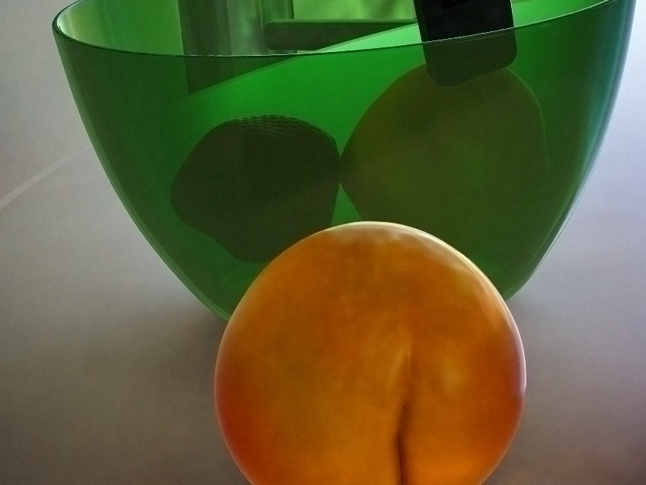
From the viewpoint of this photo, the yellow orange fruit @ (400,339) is 11 inches away.
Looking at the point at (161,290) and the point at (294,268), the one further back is the point at (161,290).
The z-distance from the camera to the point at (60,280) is 18 inches.
